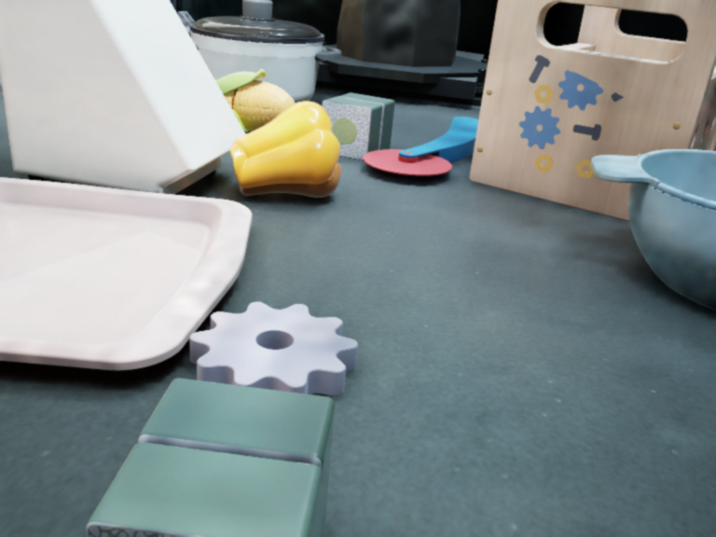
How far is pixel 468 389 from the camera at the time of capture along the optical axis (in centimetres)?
22.2

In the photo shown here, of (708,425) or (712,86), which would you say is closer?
(708,425)

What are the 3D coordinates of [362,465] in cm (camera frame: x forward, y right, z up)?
(18.4, 0.1, -5.4)

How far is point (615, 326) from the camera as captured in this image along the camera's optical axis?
10.69 inches

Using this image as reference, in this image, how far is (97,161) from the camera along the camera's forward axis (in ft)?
1.139

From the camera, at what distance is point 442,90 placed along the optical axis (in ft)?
2.179

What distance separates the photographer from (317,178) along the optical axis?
360 mm

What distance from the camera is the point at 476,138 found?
0.429 m

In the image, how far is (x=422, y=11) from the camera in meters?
0.668

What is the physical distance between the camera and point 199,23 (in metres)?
0.575

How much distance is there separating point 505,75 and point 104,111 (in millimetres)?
230

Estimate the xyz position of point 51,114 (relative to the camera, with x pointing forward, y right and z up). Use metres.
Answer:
(0.343, -0.156, 0.079)

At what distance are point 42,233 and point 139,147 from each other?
66mm

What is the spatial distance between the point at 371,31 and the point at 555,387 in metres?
0.534

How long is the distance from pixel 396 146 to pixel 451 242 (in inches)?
7.45

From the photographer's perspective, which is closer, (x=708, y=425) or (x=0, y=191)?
(x=708, y=425)

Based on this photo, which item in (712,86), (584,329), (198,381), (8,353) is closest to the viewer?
(198,381)

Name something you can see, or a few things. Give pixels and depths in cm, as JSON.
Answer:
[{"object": "pink rectangular slab", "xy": [101, 298], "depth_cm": 25.2}, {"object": "toy vegetable", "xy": [240, 76], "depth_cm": 47.8}, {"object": "pot lid", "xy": [238, 29], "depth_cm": 55.4}, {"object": "blue curved toy", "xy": [454, 139], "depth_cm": 49.1}]
